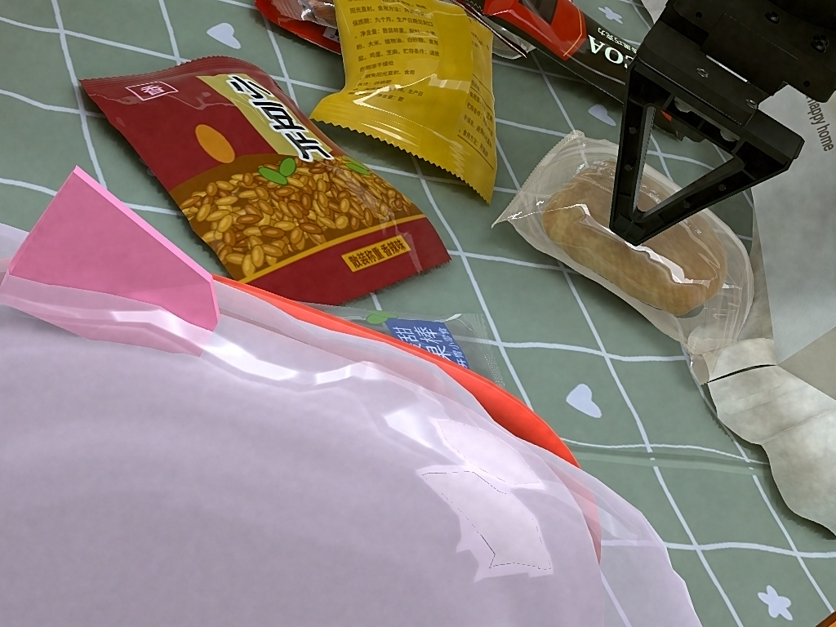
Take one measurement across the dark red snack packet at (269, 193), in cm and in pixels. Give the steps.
Real size ≈ 12.7 cm
Opposite edges: (136, 75), (378, 290)
Size in pixels = √((378 - 136)² + (290 - 75)²) = 324 px
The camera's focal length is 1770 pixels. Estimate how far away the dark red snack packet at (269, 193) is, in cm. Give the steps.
Depth = focal length × real size / size in pixels = 1770 × 12.7 / 324 = 69.4 cm
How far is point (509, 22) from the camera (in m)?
0.803
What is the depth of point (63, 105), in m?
0.654
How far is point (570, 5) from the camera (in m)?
0.838
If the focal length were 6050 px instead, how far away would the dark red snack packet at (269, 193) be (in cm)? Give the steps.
Depth = focal length × real size / size in pixels = 6050 × 12.7 / 324 = 237.1 cm
